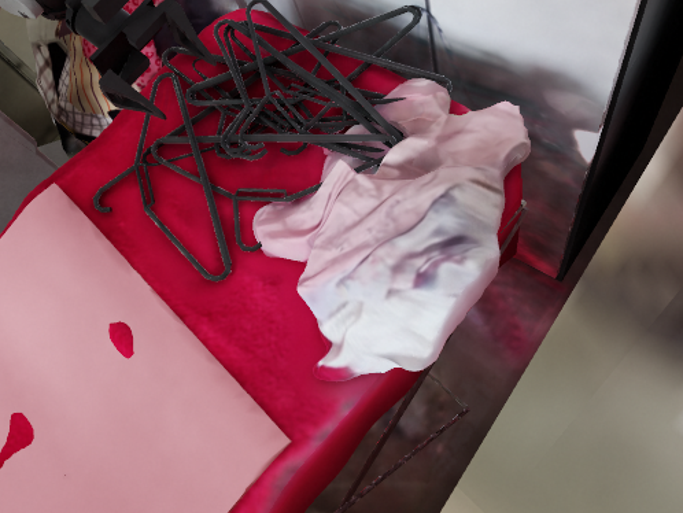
What is the distance between the pink towel at pixel [177, 457] and pixel [512, 272], measured point to point?
1068 mm
Which one's nearer, the black hanger at pixel [191, 259] or the crumpled garment at pixel [420, 236]?
The crumpled garment
I'm wondering how far pixel [491, 264] is from the black hanger at pixel [191, 259].
357 mm
Can you tell if pixel [512, 272] is more than 4000 mm away from the camera?
No
How far is the pink towel at pixel [177, 457] from me, looking through this camera?
639 mm
From pixel [472, 427], how far is the crumpled garment at pixel [420, 236]?
898 mm
Camera-to-pixel [491, 264] range?
623 mm
